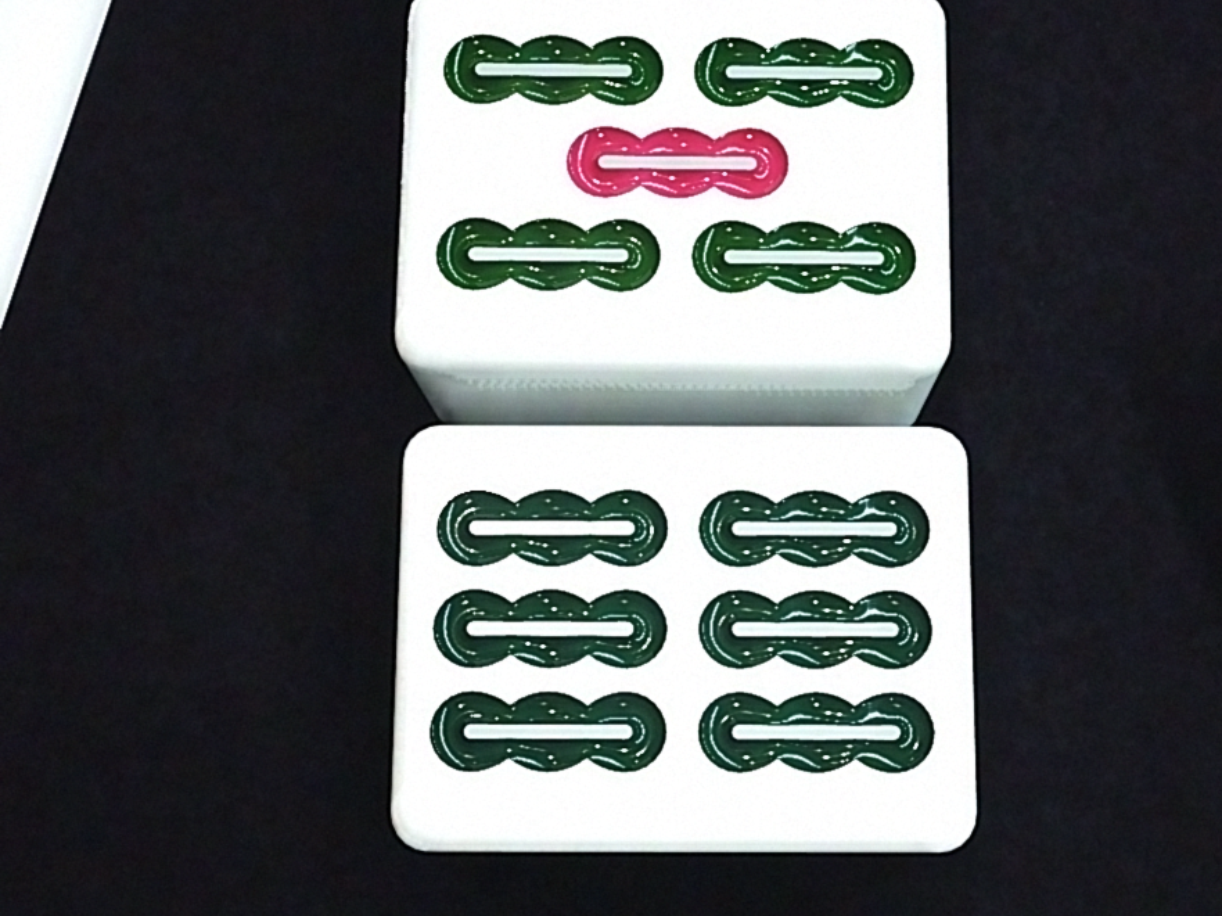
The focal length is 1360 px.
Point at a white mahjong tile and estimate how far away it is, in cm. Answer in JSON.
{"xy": [668, 699], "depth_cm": 10.2}
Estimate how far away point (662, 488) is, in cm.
10.4
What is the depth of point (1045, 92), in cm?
13.3
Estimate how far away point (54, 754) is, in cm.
12.3
